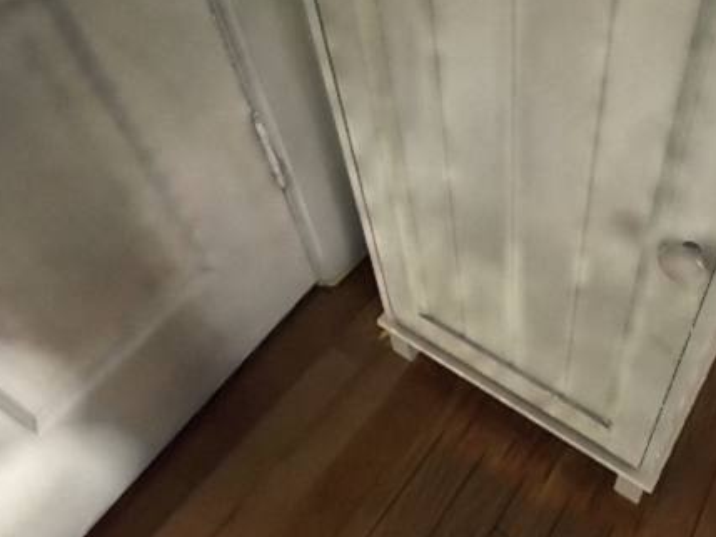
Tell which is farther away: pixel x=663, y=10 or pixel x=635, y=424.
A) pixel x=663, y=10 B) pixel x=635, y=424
B

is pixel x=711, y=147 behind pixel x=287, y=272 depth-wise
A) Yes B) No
B

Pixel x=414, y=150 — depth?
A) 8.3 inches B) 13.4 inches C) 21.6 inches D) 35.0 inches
C

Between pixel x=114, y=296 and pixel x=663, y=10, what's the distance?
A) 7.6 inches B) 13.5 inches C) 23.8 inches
C

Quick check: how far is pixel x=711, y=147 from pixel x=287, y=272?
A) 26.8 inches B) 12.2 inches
A

